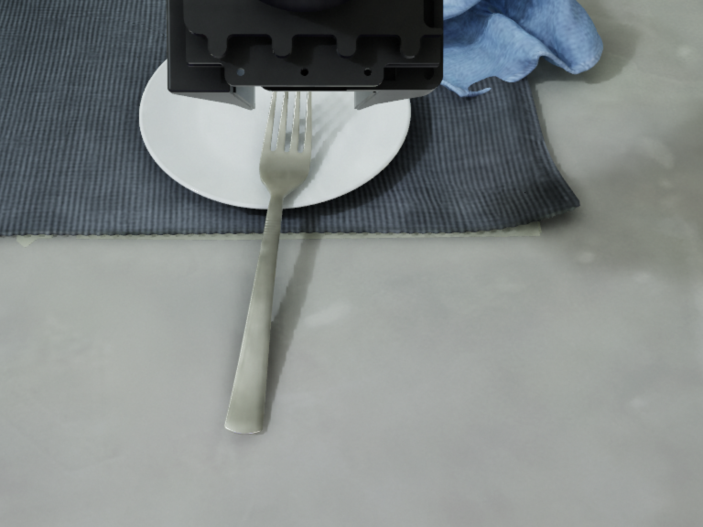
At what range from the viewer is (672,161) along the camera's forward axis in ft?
1.881

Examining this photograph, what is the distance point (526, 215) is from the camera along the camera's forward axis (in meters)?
0.542

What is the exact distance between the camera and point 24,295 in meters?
0.515

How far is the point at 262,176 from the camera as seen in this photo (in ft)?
1.788

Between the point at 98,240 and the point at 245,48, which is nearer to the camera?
the point at 245,48

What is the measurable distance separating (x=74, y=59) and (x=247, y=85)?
297 mm

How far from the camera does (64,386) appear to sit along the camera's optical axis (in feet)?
1.589

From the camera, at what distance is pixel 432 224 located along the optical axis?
541 millimetres

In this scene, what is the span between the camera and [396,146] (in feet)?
1.829

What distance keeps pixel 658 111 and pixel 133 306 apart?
296mm

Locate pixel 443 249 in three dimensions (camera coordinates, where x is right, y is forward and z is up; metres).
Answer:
(0.044, 0.535, 0.007)

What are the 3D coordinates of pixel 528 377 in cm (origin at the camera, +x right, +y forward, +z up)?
(7.8, 48.9, -5.0)

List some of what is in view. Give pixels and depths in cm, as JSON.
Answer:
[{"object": "silver fork", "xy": [248, 403], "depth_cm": 47.5}]

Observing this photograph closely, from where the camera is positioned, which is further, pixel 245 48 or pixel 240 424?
pixel 240 424

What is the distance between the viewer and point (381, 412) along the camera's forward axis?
477mm

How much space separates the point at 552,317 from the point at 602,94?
0.157 meters

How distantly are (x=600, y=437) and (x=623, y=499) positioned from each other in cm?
2.9
